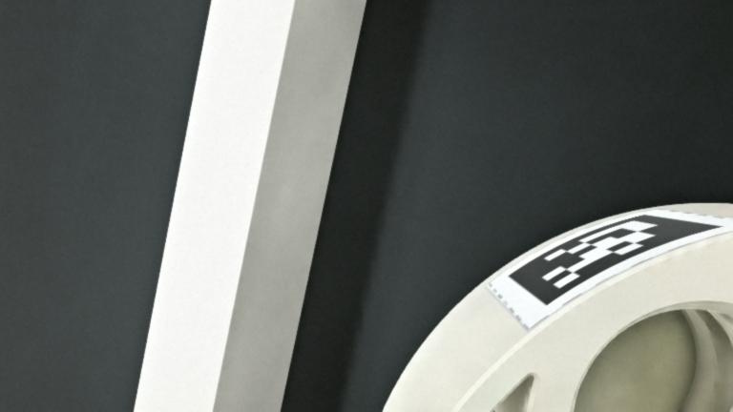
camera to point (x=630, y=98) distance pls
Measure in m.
Depth: 0.127 metres.
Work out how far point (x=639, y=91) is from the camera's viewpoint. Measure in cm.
Maybe 12.6 centimetres.
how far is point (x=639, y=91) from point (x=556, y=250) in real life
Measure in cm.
Roughly 5.9 centimetres.
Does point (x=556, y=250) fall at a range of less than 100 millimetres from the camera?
Yes.
